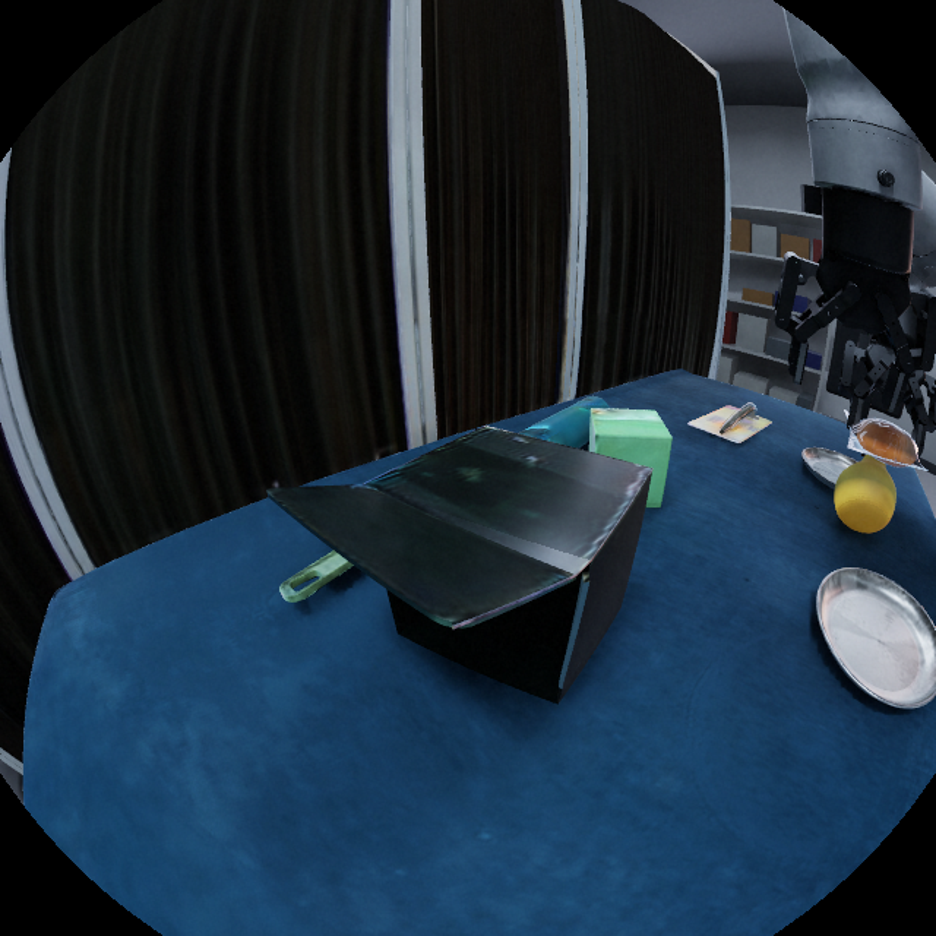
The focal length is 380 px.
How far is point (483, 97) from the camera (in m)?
0.43
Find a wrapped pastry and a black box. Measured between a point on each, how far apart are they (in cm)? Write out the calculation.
Wrapped pastry: pixel (894, 449), depth ≈ 19.3 cm
Black box: pixel (533, 521), depth ≈ 14.3 cm
Offset in the image plane ≈ 36.4 cm
Depth offset = 19.3 − 14.3 = 5.0 cm
Distance = √(offset in the image plane² + depth offset²) = √(36.4² + 5.0²) = 36.7 cm
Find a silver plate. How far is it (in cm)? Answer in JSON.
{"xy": [856, 638], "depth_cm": 14.9}
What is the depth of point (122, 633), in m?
0.18
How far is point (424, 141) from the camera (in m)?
0.39
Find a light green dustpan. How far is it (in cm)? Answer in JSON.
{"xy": [328, 568], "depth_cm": 23.5}
